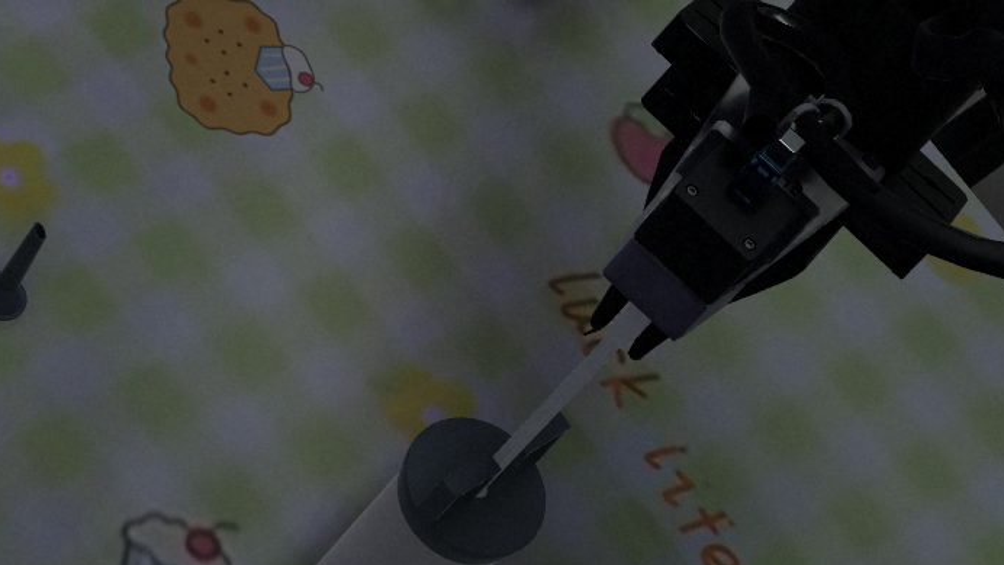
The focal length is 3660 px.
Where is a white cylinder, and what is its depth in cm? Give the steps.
Location: (427, 546)
Edges: (423, 428), (533, 538)
Size in pixels = sqrt((533 - 423)**2 + (538 - 428)**2) = 156 px
Physical size ~ 5.2 cm
Depth = focal length * physical size / size in pixels = 3660 * 5.2 / 156 = 122.0 cm
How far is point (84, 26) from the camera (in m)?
1.406
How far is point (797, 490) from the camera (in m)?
1.440
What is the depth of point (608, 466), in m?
1.406
